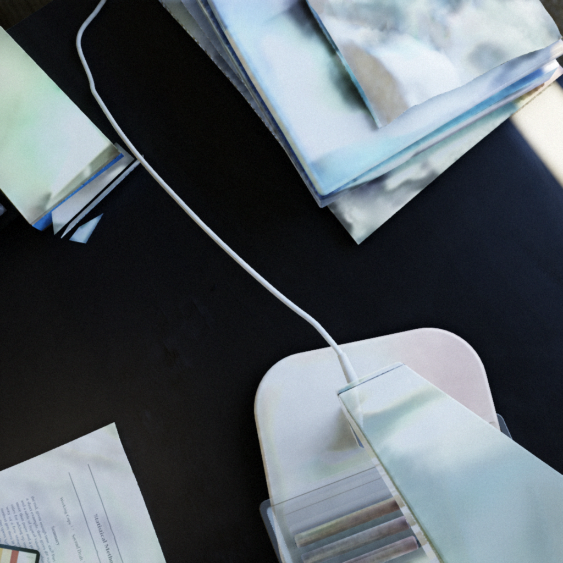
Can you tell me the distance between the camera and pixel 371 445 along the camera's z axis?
0.270 m

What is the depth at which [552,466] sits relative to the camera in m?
0.475

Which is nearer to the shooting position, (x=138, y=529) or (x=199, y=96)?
(x=138, y=529)

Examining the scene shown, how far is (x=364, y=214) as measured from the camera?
1.669ft

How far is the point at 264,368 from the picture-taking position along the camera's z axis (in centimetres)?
50.4

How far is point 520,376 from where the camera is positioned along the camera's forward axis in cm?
48.7

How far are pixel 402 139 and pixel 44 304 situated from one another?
0.309 m

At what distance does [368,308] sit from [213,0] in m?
0.268

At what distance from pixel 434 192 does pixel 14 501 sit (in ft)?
1.326

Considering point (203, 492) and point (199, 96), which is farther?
point (199, 96)

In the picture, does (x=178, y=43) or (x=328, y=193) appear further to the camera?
(x=178, y=43)

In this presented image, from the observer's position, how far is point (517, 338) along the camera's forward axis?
0.491m

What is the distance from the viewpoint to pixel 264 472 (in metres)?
0.491

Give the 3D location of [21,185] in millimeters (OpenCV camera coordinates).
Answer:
(-206, -76, 518)

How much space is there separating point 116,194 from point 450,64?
279 millimetres

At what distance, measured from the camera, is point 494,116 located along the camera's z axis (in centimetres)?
51.2

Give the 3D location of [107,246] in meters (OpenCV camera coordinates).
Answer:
(-0.141, -0.028, 0.530)
